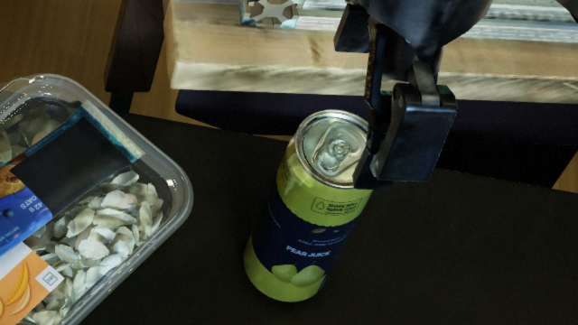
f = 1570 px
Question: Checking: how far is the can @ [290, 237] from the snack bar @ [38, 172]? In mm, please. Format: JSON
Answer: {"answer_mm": 156}

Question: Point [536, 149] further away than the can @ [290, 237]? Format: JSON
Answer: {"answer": true}

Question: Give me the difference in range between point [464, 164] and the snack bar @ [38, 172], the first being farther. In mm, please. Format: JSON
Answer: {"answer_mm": 306}

